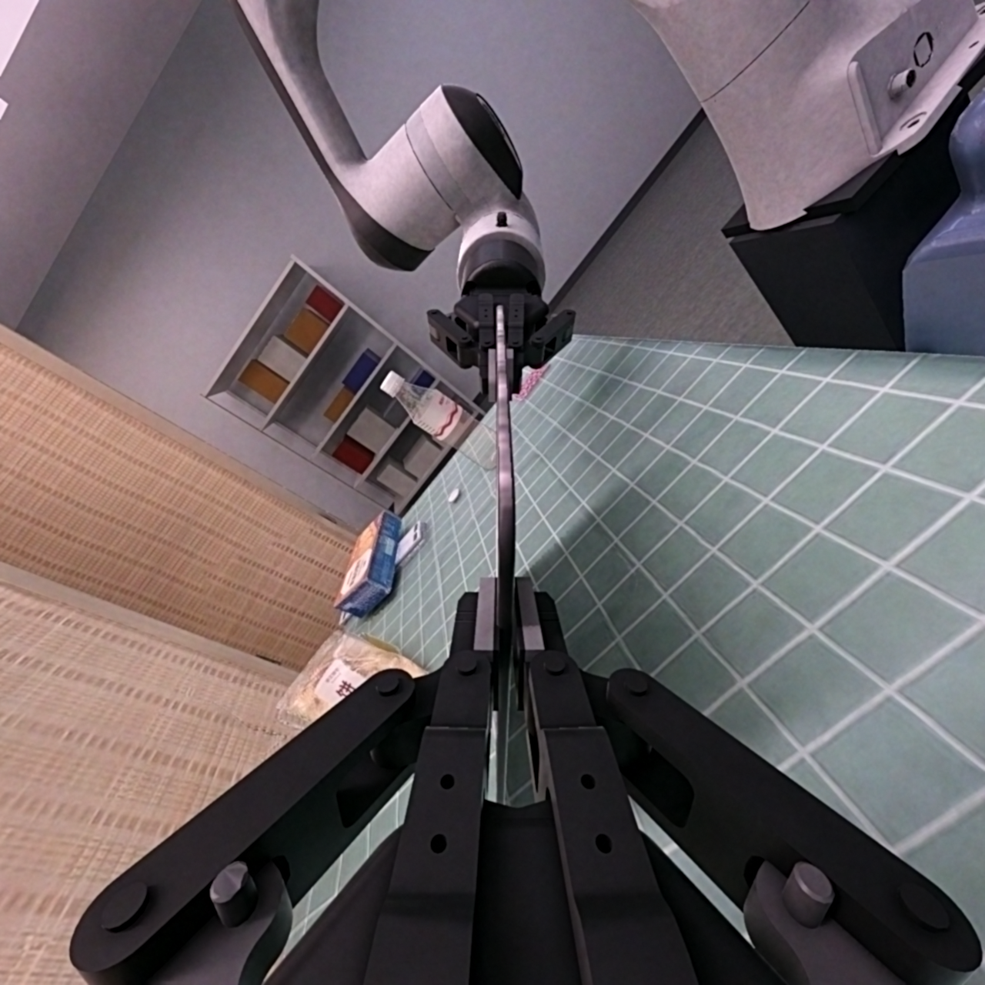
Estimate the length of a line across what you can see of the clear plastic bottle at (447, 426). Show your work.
Physical size ~ 6.2 cm
Edges: (439, 439), (460, 407)
Size in pixels = sqrt((460 - 439)**2 + (439 - 407)**2) = 38 px
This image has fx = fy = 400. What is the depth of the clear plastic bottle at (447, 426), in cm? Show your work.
Distance from the camera = focal length * physical size / size in pixels = 400 * 6.2 / 38 = 65.3 cm
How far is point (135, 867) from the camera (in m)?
0.062
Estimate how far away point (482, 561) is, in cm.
53.3
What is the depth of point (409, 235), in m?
0.417
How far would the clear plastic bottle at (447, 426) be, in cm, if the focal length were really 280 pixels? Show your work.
Distance from the camera = focal length * physical size / size in pixels = 280 * 6.2 / 38 = 45.7 cm
